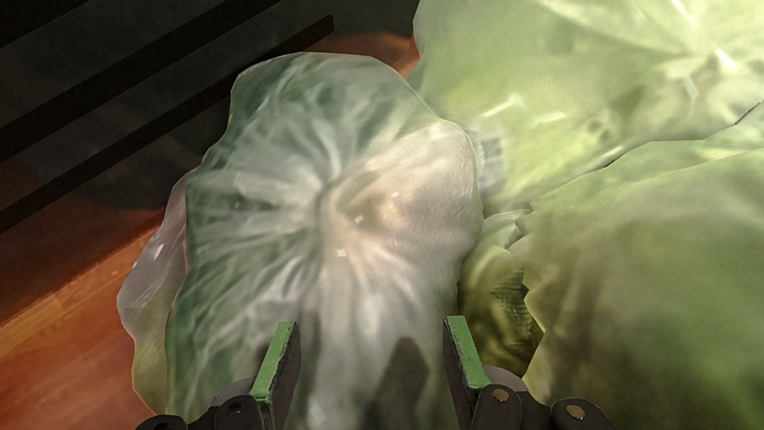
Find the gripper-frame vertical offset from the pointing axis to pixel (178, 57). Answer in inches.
up 4.7 in
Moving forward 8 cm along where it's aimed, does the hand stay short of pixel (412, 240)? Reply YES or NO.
NO
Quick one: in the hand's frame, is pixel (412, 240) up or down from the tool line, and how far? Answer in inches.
up 1.1 in
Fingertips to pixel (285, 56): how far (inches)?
8.3 in
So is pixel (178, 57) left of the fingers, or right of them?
left
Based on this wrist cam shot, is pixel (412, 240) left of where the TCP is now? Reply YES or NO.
NO
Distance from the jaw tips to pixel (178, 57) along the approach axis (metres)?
0.111 m
